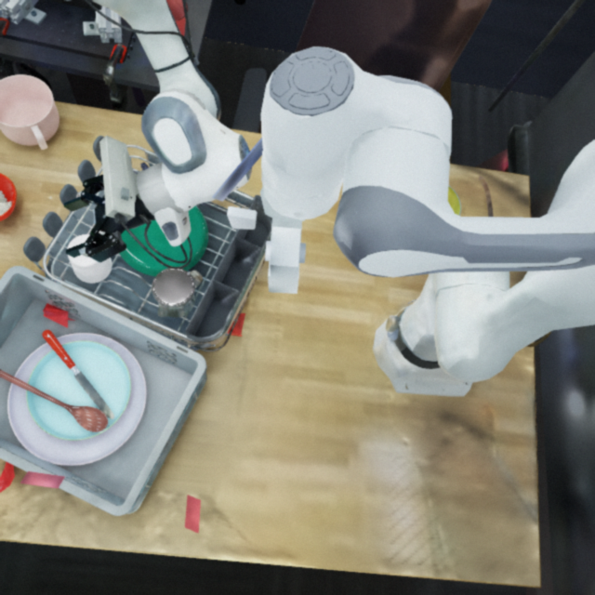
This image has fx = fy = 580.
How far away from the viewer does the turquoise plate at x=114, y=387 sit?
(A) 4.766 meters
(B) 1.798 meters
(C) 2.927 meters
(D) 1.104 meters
(D) 1.104 meters
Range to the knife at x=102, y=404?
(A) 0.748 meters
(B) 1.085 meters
(B) 1.085 meters
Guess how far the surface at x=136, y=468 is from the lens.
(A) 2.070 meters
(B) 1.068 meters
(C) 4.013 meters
(B) 1.068 meters
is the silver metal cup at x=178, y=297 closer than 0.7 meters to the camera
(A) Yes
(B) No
(B) No
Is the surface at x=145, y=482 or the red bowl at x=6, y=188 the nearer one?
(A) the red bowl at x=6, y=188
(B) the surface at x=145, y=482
(B) the surface at x=145, y=482
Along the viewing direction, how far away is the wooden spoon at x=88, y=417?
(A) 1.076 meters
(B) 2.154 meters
(A) 1.076 meters
